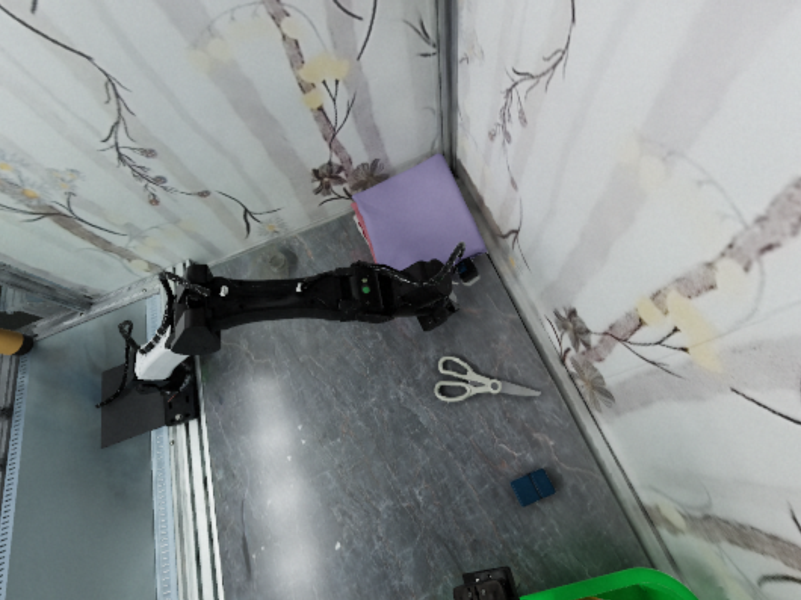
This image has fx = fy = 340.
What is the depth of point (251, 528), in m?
0.658
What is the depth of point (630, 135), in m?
0.343
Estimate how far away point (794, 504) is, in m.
0.321
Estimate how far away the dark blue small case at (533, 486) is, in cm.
56.1
